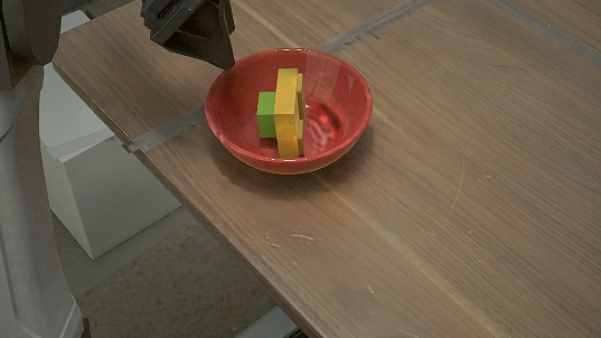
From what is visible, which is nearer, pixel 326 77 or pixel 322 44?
pixel 326 77

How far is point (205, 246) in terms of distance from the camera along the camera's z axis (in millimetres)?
1879

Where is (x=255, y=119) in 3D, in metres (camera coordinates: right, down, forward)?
(-0.046, -0.051, 0.886)

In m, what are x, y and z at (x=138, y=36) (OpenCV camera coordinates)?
(-0.187, -0.153, 0.991)

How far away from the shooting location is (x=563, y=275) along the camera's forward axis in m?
0.756

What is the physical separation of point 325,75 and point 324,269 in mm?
222

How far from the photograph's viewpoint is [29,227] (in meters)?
0.493

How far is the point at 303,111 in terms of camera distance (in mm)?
852

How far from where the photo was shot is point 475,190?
82.4 cm

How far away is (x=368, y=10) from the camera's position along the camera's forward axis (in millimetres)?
1018

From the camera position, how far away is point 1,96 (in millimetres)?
443

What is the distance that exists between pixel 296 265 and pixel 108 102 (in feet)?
0.968

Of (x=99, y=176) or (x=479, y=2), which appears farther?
(x=99, y=176)

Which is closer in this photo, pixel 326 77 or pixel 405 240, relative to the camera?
pixel 405 240

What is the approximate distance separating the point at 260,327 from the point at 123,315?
0.951 ft

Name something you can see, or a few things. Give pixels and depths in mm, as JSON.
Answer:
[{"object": "yellow block", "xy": [289, 96], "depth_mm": 816}]

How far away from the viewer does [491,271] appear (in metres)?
0.760

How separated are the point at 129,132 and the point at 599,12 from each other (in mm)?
564
